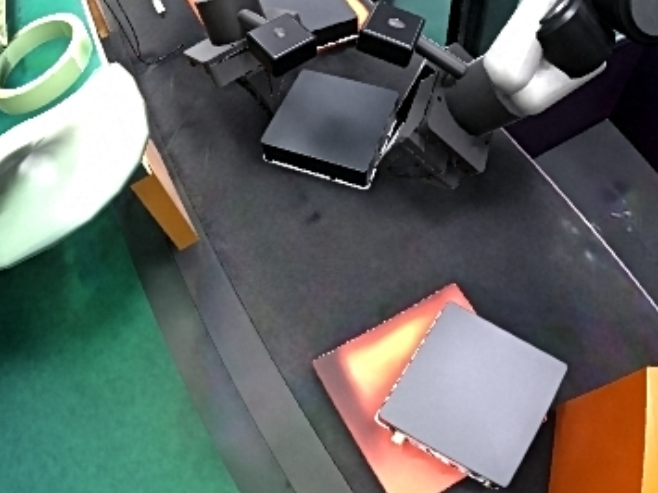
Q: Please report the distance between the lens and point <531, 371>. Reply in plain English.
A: Close to 33.0 cm.
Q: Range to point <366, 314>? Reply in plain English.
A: Looks like 40.2 cm.
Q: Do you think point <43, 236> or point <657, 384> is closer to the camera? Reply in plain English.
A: That would be point <657, 384>.
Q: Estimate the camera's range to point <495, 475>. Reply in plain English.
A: Depth: 30.1 cm.
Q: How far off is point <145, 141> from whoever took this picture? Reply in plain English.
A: Roughly 28.5 cm.
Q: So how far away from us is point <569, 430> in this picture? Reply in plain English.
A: About 31.2 cm.
